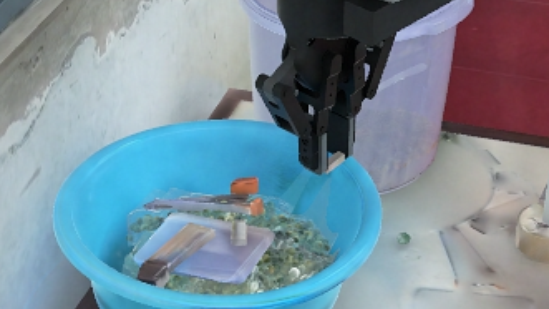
What is the true 3D distance from the brown lighter seen at x=160, y=271 to the point at x=174, y=259? Tell me briefly.
Best guess: 21 mm.
Estimate the camera's range to the brown lighter seen at x=160, y=271. Tell me briefly.
It's 1004 mm away.
how far is the pea bag seen at x=299, y=228 from the grey orange utensil seen at x=239, y=206 in real life
Tell me briefly.
Around 51 mm.
What is the depth value of the point at x=174, y=259? Tell me briefly.
It's about 1021 mm away.
For this image, determine the depth of the grey orange utensil seen at x=239, y=206. Tell me briefly.
Depth: 1092 mm.
